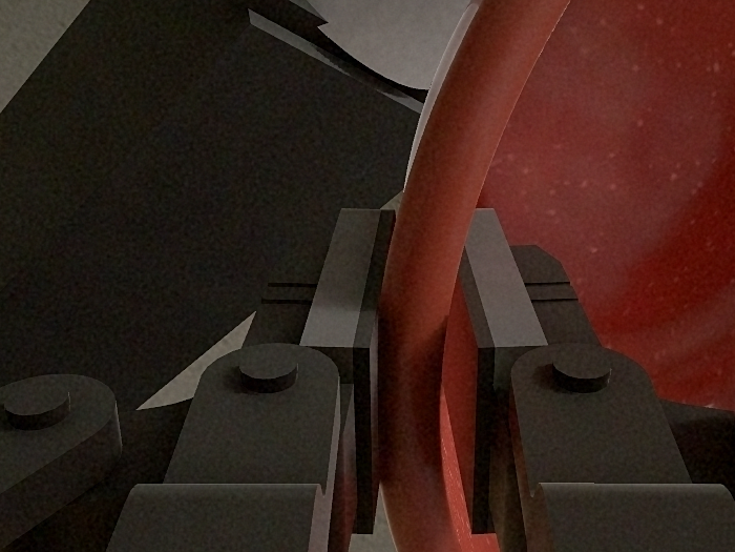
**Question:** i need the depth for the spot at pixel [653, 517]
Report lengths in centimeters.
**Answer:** Estimated at 6.1 centimeters.

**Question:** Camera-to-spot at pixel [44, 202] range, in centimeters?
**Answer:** I'd say 53.7 centimeters.

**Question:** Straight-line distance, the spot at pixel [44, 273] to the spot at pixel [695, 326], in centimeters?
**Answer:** I'd say 42.1 centimeters.

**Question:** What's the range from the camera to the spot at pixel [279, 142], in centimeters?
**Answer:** Somewhere near 49.0 centimeters.

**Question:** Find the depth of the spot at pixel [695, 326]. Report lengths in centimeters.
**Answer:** That's 19.8 centimeters.

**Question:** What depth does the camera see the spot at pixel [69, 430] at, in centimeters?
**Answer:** Looks like 8.0 centimeters.

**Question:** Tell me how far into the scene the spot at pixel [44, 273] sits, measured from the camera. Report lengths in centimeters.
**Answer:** Around 54.2 centimeters.

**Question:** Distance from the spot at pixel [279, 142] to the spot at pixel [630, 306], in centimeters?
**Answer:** Just about 32.3 centimeters.

